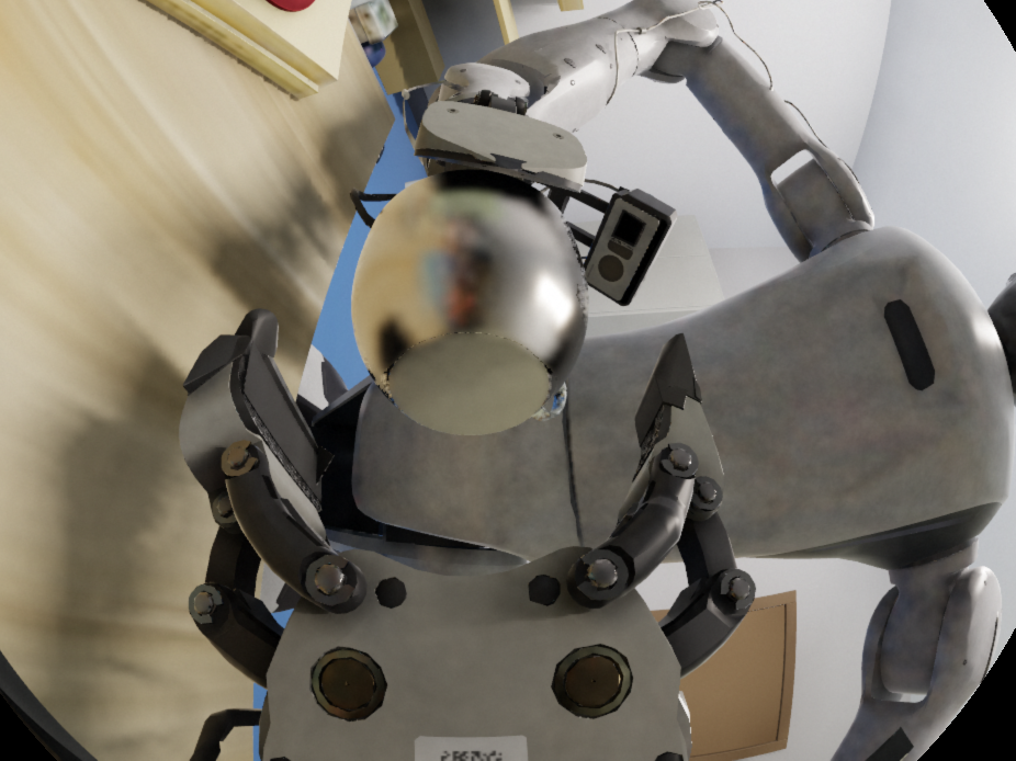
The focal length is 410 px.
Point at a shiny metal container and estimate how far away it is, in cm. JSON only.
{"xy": [437, 330], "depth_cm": 9.8}
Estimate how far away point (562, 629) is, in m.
0.055
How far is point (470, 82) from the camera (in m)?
0.269
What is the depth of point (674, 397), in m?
0.101
